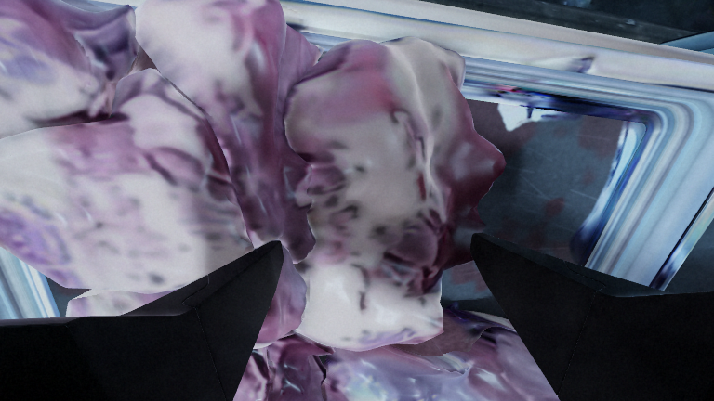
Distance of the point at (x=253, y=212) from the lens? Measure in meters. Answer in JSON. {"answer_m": 0.120}
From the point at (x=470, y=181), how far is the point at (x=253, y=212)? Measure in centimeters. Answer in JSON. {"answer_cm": 11.5}
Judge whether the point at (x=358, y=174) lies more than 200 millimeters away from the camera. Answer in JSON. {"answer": false}
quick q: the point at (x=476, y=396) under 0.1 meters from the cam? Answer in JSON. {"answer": false}
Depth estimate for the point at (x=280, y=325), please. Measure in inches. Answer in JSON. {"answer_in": 5.3}
